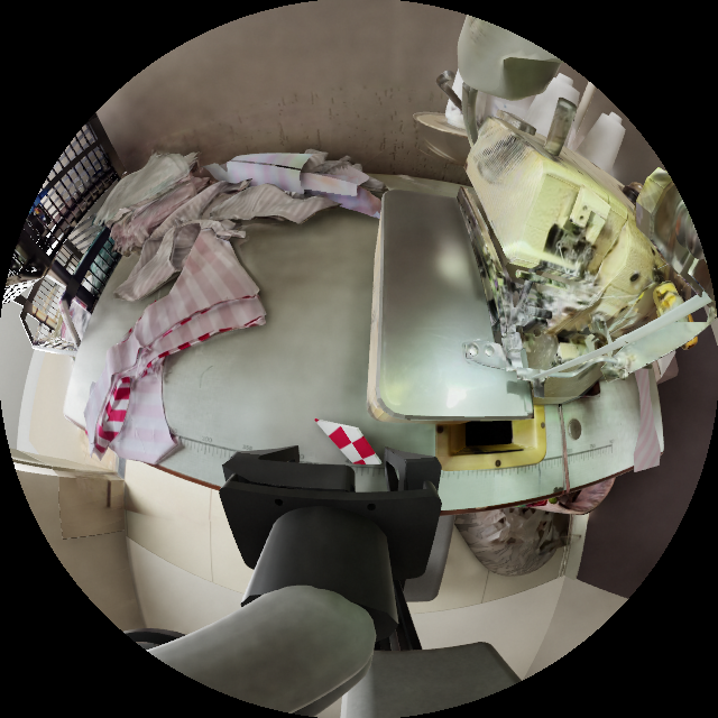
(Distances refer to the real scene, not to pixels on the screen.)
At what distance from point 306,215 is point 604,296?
12.99 inches

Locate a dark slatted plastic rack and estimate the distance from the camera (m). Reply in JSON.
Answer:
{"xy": [86, 297], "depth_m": 0.267}

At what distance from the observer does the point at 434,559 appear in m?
0.59

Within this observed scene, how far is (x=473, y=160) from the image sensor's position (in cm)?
12.2

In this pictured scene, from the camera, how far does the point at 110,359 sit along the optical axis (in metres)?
0.22

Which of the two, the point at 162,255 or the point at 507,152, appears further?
the point at 162,255

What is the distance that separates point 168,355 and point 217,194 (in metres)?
0.27

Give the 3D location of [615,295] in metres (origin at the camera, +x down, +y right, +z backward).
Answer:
(-0.038, 0.155, -0.089)

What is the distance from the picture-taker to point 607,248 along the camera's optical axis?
77mm

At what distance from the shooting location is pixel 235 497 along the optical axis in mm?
92

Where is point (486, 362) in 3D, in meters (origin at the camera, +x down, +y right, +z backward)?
(0.002, 0.080, -0.142)

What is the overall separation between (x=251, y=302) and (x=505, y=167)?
0.27 metres

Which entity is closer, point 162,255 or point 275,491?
point 275,491

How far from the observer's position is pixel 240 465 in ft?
0.37

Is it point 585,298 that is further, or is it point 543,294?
point 543,294

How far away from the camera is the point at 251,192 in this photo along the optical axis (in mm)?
309

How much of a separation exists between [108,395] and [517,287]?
474 millimetres

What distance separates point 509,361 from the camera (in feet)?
0.46
